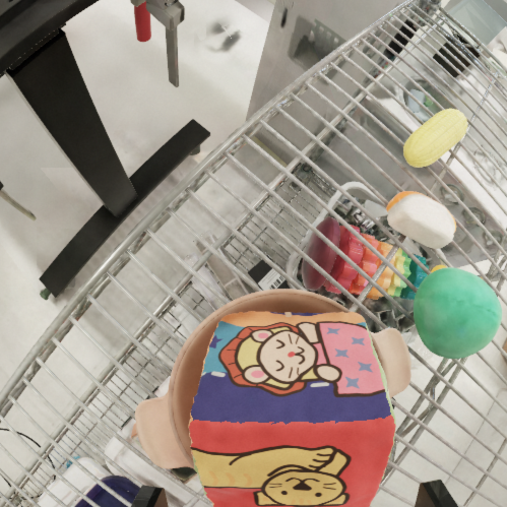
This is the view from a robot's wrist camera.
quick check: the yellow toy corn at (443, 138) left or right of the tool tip right
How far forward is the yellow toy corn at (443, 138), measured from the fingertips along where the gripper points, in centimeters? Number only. 15.6
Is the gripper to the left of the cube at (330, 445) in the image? Yes.
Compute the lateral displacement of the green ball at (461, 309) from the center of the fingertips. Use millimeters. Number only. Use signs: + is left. -118
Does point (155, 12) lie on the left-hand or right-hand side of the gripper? left
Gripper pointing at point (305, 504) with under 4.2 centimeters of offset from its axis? Yes.
